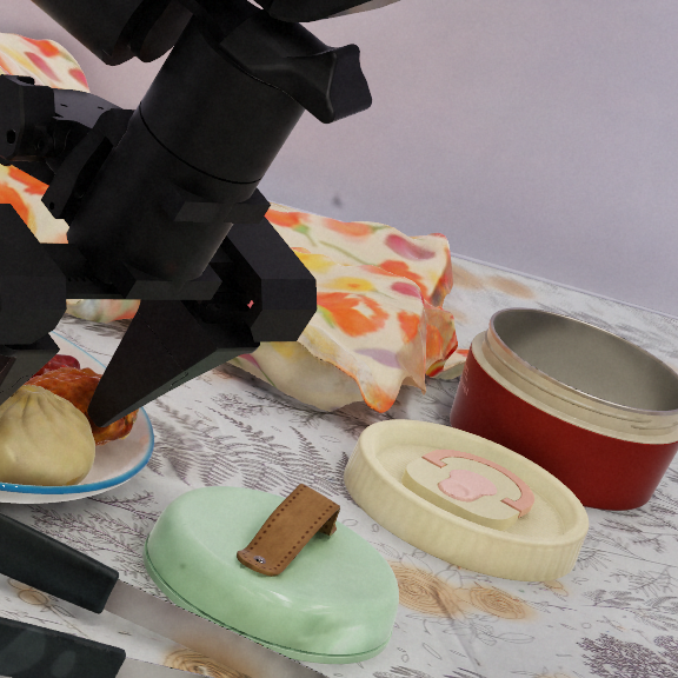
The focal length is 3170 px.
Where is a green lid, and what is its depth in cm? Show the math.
Position in the image: (323, 610)
Edge pixels: (164, 509), (395, 616)
Apparent size = sqrt((395 - 164)**2 + (616 - 509)**2) = 255 px
Physical size ~ 10.7 cm
Distance = focal length * physical size / apparent size = 3170 * 10.7 / 255 = 133.0 cm
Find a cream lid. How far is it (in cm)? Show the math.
Position in the image: (430, 484)
Edge pixels: (352, 452), (581, 548)
Apparent size = sqrt((581 - 352)**2 + (548 - 452)**2) = 248 px
Physical size ~ 11.6 cm
Distance = focal length * physical size / apparent size = 3170 * 11.6 / 248 = 148.3 cm
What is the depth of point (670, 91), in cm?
189.4
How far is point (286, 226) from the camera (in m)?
1.707
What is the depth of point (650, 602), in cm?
149.3
